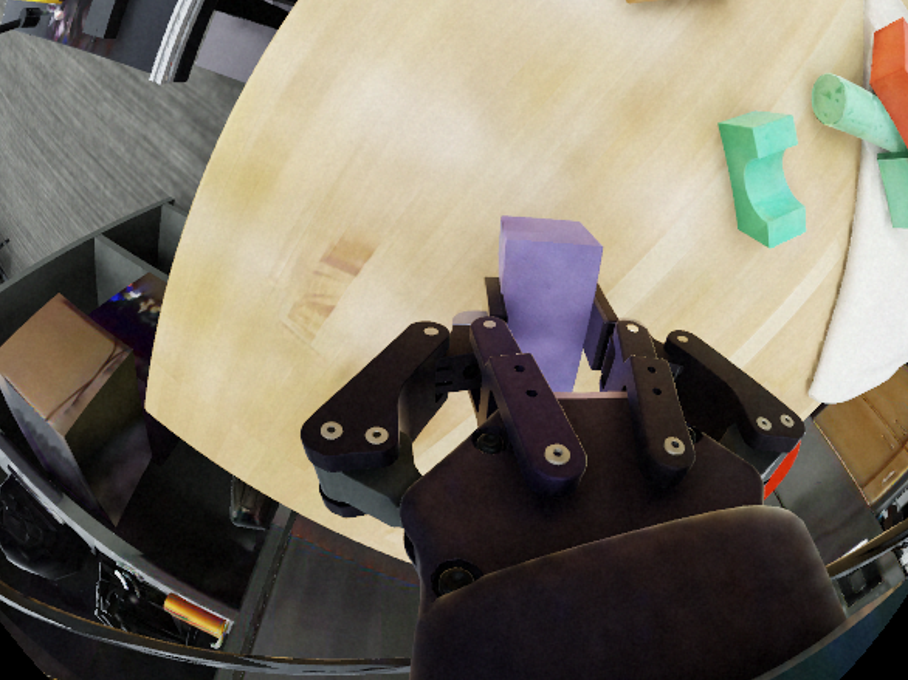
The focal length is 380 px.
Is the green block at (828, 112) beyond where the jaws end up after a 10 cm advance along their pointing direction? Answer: No.
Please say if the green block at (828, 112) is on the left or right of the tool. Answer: Right.
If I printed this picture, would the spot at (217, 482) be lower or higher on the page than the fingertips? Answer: Lower.
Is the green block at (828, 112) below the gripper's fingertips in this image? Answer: No.
